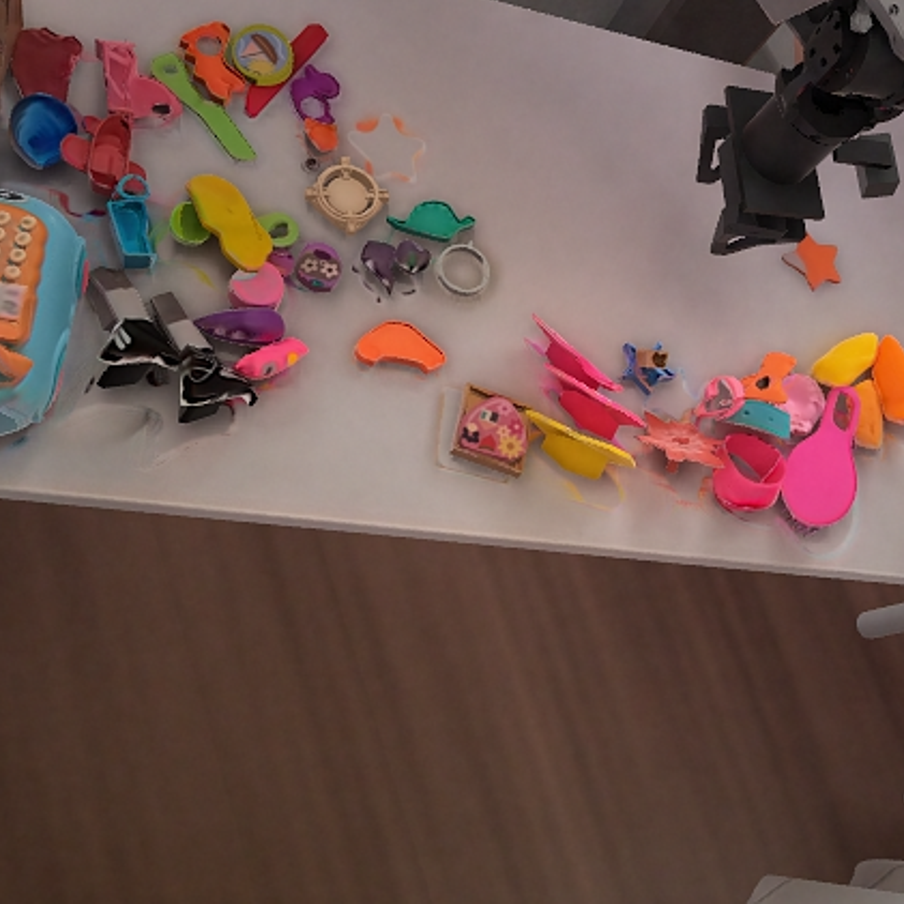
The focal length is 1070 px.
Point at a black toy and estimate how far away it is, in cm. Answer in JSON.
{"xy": [123, 312], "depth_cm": 72.2}
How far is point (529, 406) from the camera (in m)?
0.81
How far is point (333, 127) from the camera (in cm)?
83.6
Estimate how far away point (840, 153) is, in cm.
78.4
